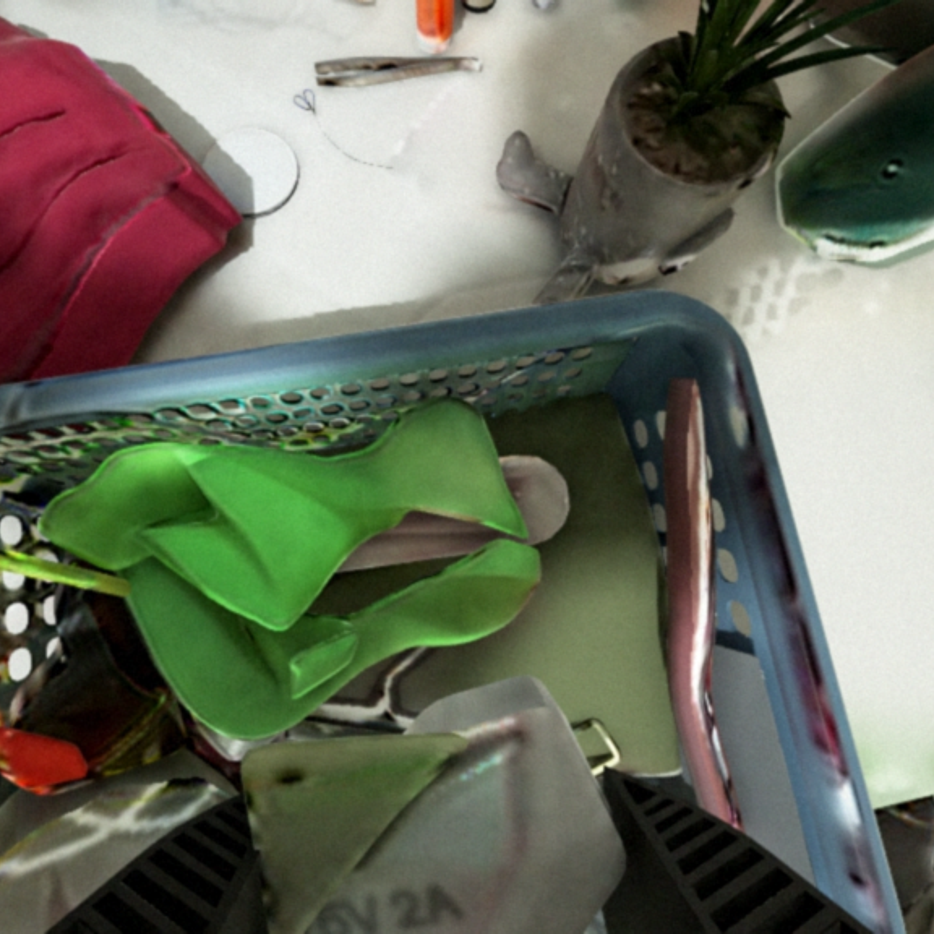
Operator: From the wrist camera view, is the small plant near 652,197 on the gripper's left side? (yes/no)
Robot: No
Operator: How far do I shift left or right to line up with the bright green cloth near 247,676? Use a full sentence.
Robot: To line the gripper up with the bright green cloth near 247,676, it needs to move 5.9 cm to the left.
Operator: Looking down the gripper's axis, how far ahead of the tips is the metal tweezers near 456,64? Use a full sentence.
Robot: The forward offset of the metal tweezers near 456,64 from the gripper's fingertips along the gripper's pointing direction is 15.4 cm.
